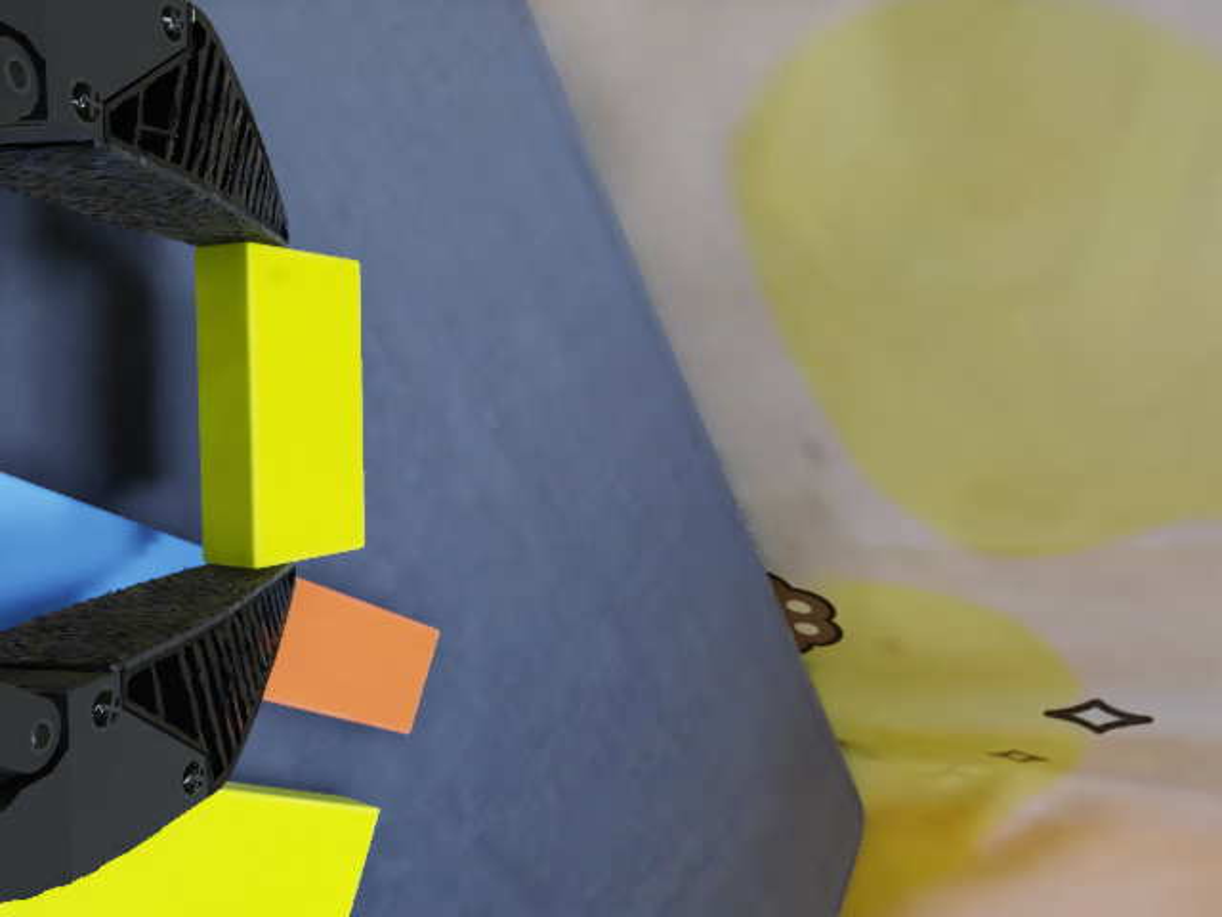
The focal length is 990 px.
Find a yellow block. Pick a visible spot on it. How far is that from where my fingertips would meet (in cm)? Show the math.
Where the fingertips would meet: at (280, 406), depth ≈ 19.8 cm
Yellow block: at (260, 501), depth ≈ 17.6 cm
Ahead = object depth − fingertip depth = 17.6 − 19.8 = -2.2 cm
Right of the fingertips ≈ 0.4 cm
Down from the fingertips ≈ 1.8 cm
Straight-line distance = √(ahead² + right² + down²) = √((-2.2)² + 0.4² + 1.8²) = 2.9 cm
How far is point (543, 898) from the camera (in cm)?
33.8
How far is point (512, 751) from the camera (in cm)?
32.2
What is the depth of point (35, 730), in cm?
11.1
